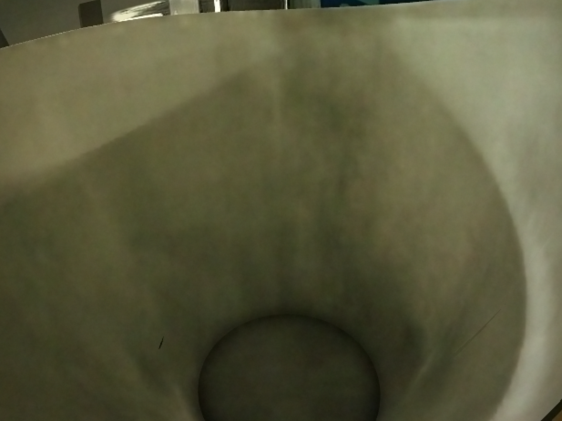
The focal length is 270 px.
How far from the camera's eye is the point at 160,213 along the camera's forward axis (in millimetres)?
62

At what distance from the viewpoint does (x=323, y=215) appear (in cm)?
7.9

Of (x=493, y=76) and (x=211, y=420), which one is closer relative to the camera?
(x=493, y=76)

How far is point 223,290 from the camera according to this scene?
85 mm

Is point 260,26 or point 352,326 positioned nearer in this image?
point 260,26

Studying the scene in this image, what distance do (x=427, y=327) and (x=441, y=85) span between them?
52 millimetres

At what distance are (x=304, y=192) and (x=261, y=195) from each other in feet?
0.04

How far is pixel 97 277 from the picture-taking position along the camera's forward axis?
4.5 cm

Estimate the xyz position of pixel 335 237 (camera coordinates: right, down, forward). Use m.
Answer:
(0.017, 0.008, 0.080)

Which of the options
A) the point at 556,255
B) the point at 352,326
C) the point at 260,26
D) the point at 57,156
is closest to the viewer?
the point at 556,255

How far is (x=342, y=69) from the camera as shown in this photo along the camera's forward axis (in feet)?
0.20

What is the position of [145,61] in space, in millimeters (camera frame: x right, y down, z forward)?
(-30, -33, 48)

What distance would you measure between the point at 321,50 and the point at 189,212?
55mm

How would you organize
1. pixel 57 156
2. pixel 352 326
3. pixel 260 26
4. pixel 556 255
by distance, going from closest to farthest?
pixel 556 255 → pixel 57 156 → pixel 260 26 → pixel 352 326

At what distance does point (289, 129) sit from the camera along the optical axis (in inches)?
2.79

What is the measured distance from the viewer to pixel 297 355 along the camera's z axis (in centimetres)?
8.3

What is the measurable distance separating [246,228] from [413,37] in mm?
69

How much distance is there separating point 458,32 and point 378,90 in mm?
25

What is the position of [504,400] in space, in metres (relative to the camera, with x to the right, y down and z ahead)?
(0.018, 0.016, 0.012)

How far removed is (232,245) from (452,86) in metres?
0.07

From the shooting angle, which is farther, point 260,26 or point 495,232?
point 260,26

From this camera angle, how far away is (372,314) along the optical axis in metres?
0.08

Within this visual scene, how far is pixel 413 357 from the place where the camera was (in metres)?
0.05
